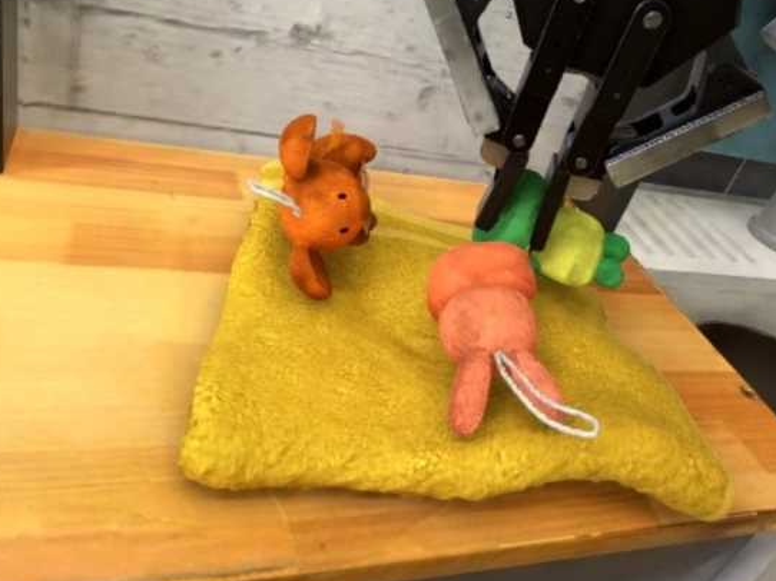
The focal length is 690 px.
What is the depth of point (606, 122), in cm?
25.6
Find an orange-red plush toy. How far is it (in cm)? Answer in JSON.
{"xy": [476, 285], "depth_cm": 24.5}
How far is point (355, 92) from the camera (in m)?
0.388
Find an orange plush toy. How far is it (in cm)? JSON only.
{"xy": [311, 175], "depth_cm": 25.7}
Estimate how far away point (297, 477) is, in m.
0.208
